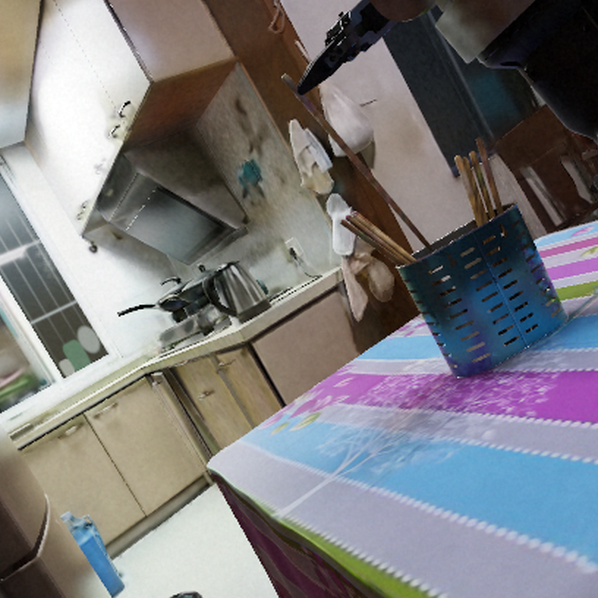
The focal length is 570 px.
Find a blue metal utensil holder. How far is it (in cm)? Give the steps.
Position in the image: (478, 327)
Edges: (453, 230), (518, 354)
Apparent size = √((518 − 453)² + (354 − 230)²) = 140 px
Real size ≈ 16.2 cm
Distance = focal length × real size ÷ apparent size = 570 × 16.2 ÷ 140 = 66.0 cm
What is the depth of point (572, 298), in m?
0.69
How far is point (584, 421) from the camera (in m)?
0.42
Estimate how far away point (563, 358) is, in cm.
54.5
